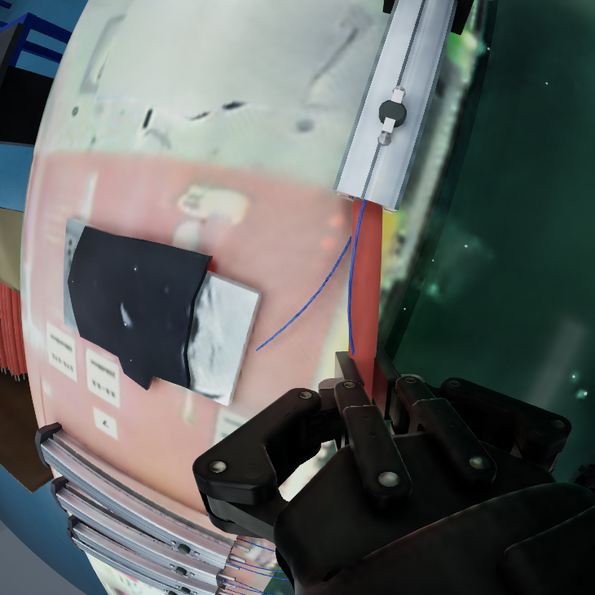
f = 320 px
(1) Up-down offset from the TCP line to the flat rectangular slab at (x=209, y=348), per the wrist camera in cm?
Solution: up: 0.3 cm
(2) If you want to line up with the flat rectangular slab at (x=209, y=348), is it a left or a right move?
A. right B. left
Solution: B
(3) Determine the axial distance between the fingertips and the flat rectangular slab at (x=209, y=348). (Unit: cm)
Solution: 2.4 cm
